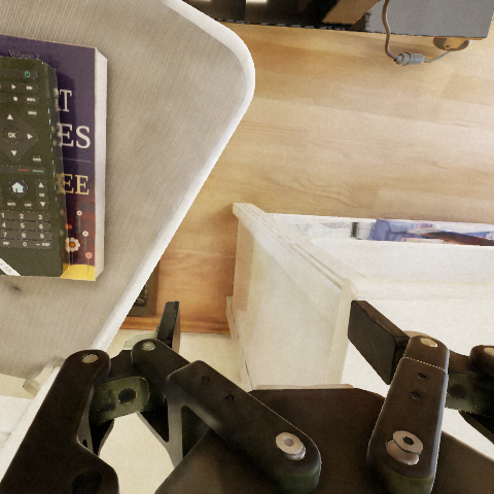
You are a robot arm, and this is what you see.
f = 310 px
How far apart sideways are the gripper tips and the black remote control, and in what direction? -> Left: 6.4 in
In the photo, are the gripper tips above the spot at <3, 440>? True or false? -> True
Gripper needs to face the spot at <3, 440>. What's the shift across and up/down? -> Left: 8.3 in, down: 6.3 in
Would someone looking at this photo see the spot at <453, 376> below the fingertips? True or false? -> True
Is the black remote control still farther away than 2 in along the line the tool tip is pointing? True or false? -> True
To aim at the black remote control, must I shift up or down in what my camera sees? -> Up
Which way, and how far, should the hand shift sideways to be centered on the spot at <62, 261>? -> Left: 5.8 in
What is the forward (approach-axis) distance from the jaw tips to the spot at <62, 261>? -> 3.6 in
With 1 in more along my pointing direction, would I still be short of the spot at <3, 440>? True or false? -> True
